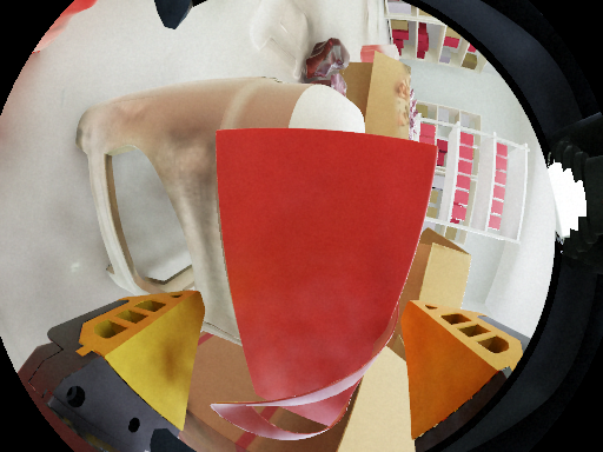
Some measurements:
[request] Which object lies further away from the lens, the dark red bag at (326,58) or the surface at (373,379)?
[1] the dark red bag at (326,58) [2] the surface at (373,379)
[reply] [1]
[request] Distance of the surface at (178,125) from the lens?
[1] 7.8 inches [2] 4.1 inches [3] 1.1 inches [4] 2.1 inches
[reply] [2]
[request] For the log: distance between the red gift box at (307,241) and the dark red bag at (326,58)?
[1] 30.9 inches [2] 133.4 inches [3] 81.9 inches [4] 50.3 inches
[reply] [1]
[request] Where along the depth axis is the surface at (313,320), counting from the camera?
[1] 0.3 inches [2] 1.2 inches [3] 2.6 inches [4] 0.6 inches
[reply] [3]
[request] Report the depth value at the red gift box at (307,241).
[1] 2.2 inches [2] 1.2 inches
[reply] [1]
